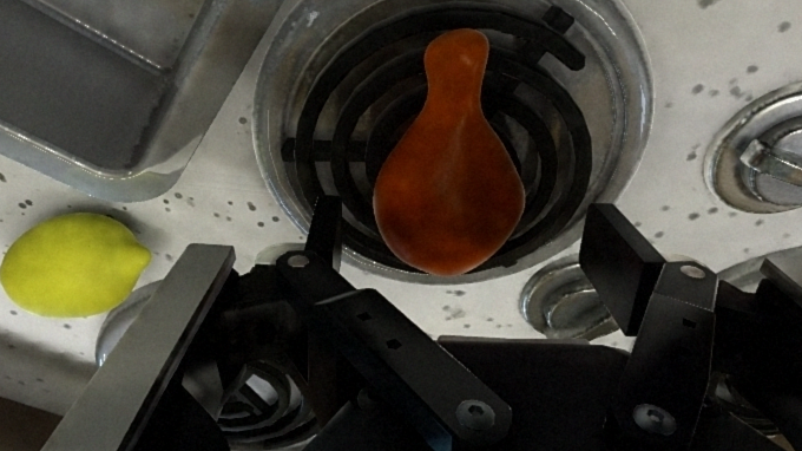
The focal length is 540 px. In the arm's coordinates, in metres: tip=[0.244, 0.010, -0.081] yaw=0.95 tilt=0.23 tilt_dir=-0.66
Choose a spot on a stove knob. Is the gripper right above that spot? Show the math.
Stove knob: pixel (782, 150)
Going straight down, the gripper lands at: (454, 183)
Error right in the image ≈ 0.106 m
Error up in the image ≈ 0.015 m
Image right, in the arm's axes = (cos(yaw), sin(yaw)) = (cos(0.95), sin(0.95)) = (0.582, 0.813)
Image up, in the arm's axes = (-sin(yaw), cos(yaw)) = (-0.813, 0.582)
Move = error right × image right + error up × image up = 0.106 × (0.582, 0.813) + 0.015 × (-0.813, 0.582) = (0.049, 0.095) m
Goal = tip + move = (0.244, 0.010) + (0.049, 0.095) = (0.293, 0.105) m
Distance to move = √(0.049² + 0.095²) = 0.107 m
Lined up (within 0.02 m)? 0.107 ≥ 0.02, so no
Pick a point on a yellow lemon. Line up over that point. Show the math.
Yellow lemon: pixel (73, 256)
Going straight down, the gripper lands at: (454, 183)
Error right in the image ≈ -0.131 m
Error up in the image ≈ -0.025 m
Image right, in the arm's axes = (cos(yaw), sin(yaw)) = (cos(0.95), sin(0.95)) = (0.582, 0.813)
Image up, in the arm's axes = (-sin(yaw), cos(yaw)) = (-0.813, 0.582)
Move = error right × image right + error up × image up = -0.131 × (0.582, 0.813) + (-0.025) × (-0.813, 0.582) = (-0.056, -0.121) m
Goal = tip + move = (0.244, 0.010) + (-0.056, -0.121) = (0.188, -0.111) m
Distance to move = √((-0.056)² + (-0.121)²) = 0.133 m
Lined up already (within 0.02 m)? 0.133 ≥ 0.02, so no
